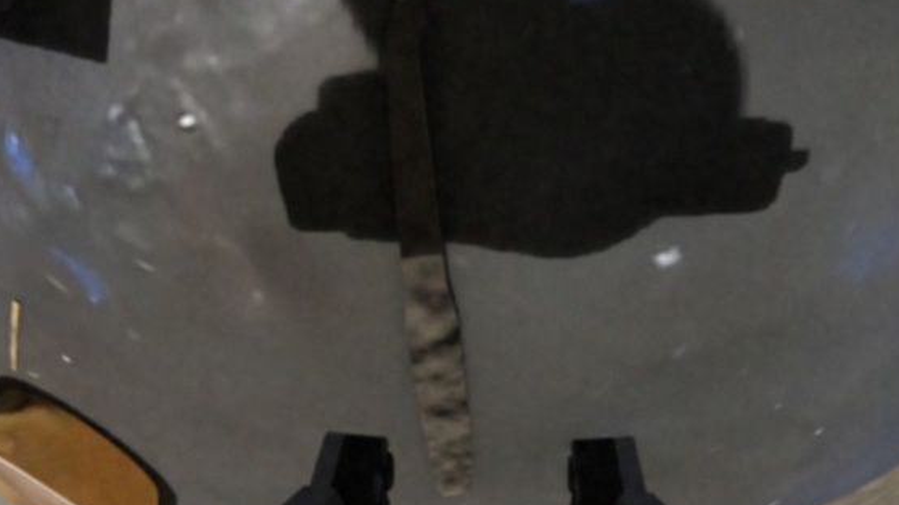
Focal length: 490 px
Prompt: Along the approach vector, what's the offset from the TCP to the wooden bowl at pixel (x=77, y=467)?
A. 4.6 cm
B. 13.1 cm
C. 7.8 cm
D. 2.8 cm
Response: A. 4.6 cm

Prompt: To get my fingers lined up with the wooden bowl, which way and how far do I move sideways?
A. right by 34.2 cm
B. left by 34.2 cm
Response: B. left by 34.2 cm

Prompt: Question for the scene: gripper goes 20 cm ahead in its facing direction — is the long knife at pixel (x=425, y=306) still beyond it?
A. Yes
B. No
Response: B. No

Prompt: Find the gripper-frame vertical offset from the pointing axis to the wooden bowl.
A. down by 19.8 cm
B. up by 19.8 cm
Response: A. down by 19.8 cm

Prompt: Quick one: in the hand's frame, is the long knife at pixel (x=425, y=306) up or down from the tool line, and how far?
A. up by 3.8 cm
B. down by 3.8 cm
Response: B. down by 3.8 cm

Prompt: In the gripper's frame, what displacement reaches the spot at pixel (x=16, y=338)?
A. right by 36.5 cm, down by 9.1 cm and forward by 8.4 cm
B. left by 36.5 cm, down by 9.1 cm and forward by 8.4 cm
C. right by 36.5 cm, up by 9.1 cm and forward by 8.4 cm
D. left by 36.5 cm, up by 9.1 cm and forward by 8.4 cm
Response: B. left by 36.5 cm, down by 9.1 cm and forward by 8.4 cm

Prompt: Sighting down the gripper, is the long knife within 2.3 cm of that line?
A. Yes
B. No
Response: B. No

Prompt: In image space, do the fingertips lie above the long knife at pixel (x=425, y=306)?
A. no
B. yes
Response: A. no

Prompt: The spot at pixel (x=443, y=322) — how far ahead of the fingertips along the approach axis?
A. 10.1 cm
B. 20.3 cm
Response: A. 10.1 cm

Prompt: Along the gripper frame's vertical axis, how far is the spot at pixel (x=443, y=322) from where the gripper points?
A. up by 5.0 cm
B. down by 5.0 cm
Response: B. down by 5.0 cm

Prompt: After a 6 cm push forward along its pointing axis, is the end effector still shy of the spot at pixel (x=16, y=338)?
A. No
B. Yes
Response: B. Yes

